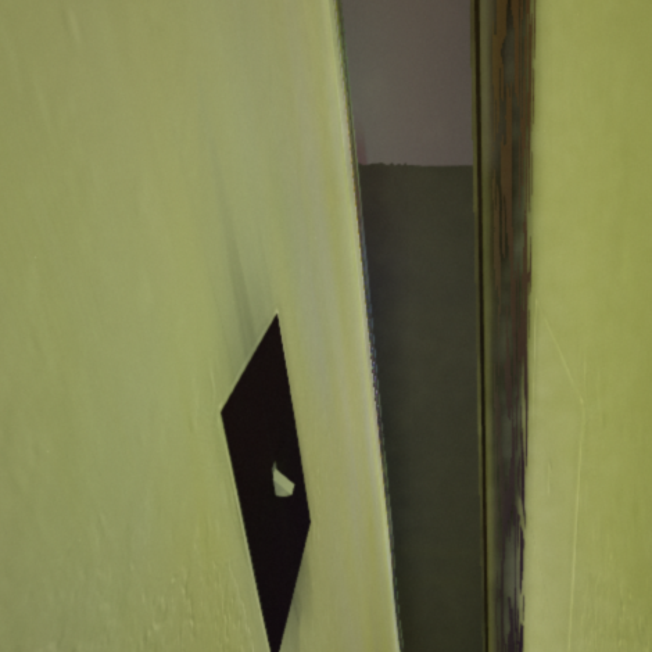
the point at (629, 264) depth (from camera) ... 12.1 centimeters
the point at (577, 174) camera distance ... 15.9 centimeters
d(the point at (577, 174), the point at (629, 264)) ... 4.9 centimeters
